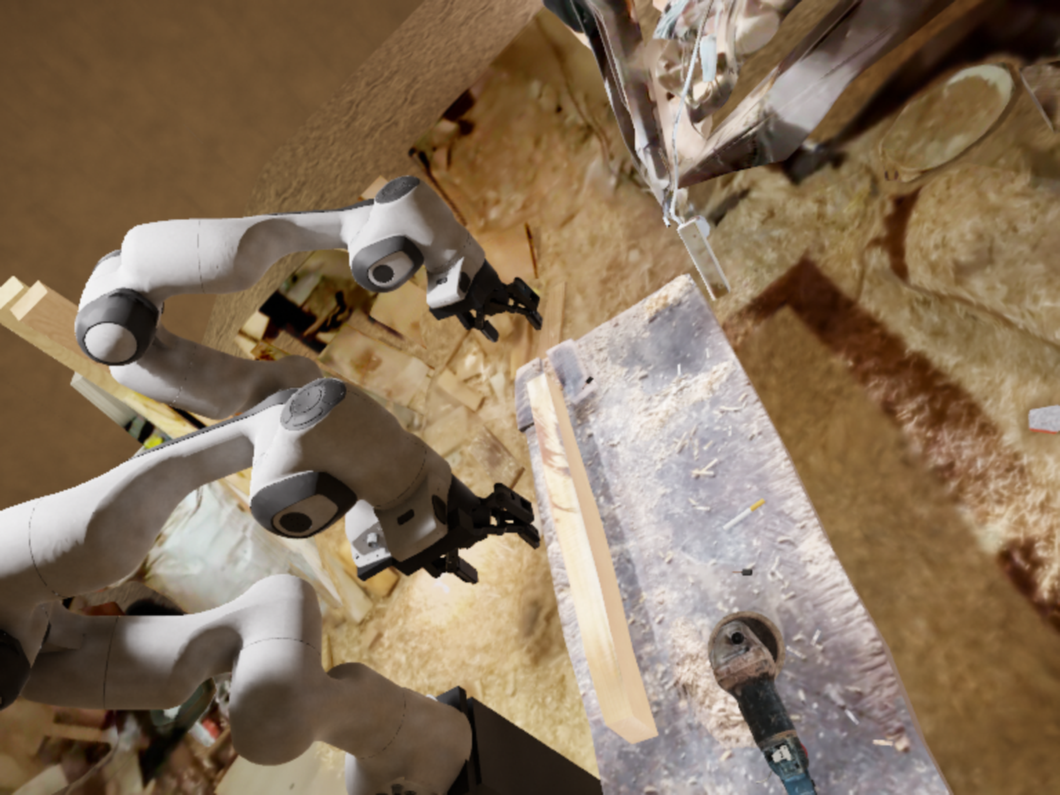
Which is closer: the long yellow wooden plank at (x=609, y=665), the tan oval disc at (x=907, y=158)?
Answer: The long yellow wooden plank
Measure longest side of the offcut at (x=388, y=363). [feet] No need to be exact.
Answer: Approx. 1 ft
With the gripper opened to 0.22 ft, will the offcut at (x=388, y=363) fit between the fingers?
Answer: No
